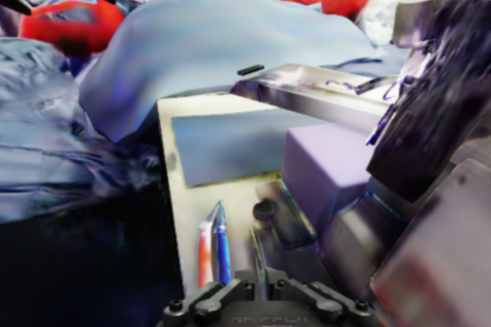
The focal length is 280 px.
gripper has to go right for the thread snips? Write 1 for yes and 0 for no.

0

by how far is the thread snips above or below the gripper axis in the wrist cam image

2.1 cm up

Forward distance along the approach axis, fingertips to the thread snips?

about 2.8 cm

